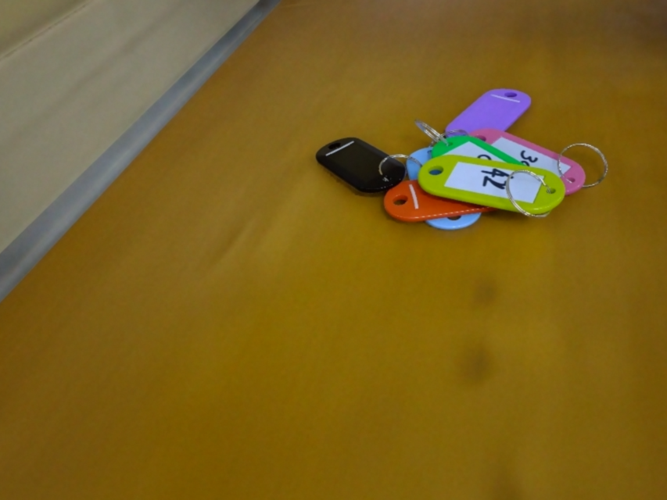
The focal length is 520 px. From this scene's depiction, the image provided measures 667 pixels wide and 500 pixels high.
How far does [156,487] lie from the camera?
0.133 meters

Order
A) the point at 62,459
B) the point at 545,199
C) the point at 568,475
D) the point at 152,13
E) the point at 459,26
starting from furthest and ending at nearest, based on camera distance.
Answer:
1. the point at 459,26
2. the point at 152,13
3. the point at 545,199
4. the point at 62,459
5. the point at 568,475

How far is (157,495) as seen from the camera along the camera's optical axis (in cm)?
13.2

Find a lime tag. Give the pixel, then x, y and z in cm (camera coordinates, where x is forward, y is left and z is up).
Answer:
(538,191), at (17.3, -6.8, 2.0)

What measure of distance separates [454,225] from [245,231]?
0.257 feet

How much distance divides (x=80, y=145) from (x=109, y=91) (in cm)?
2.9

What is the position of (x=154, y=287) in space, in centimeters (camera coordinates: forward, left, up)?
(18.5, 6.4, -1.3)

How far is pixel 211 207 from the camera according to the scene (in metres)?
0.215

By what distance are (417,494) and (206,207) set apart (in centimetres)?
13.9

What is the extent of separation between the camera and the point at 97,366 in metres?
0.164

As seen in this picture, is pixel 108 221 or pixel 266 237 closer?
pixel 266 237

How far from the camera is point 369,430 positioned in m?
0.136

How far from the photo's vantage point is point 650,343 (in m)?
0.142

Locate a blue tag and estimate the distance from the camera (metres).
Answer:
(463, 222), 0.183 metres

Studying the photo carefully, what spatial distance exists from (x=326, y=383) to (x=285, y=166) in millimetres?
111

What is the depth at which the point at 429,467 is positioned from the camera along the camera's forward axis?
0.416 feet

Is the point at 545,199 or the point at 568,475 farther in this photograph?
the point at 545,199

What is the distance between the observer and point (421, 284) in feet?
0.553

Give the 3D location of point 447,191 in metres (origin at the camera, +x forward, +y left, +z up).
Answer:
(0.180, -0.039, 0.020)
